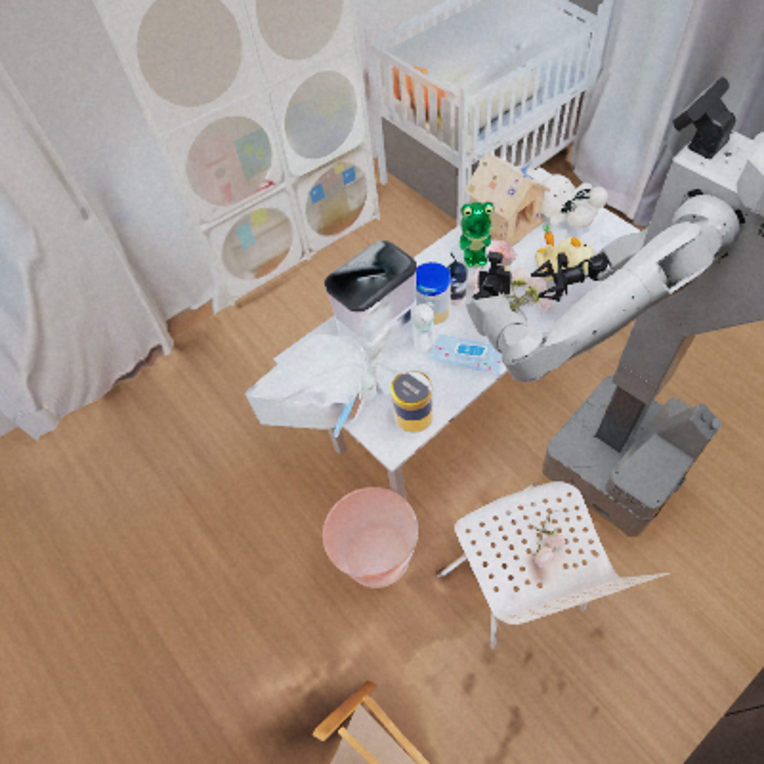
> How much is the width of the bin @ [384, 551]? Measure in metres.
0.35 meters
> quick check: the white rabbit plush toy @ [583, 203] or the white perforated chair @ [530, 594] closer to cam?
the white perforated chair
> The bin @ [384, 551] or the container @ [379, 331]: which one is nearer the camera?
the container
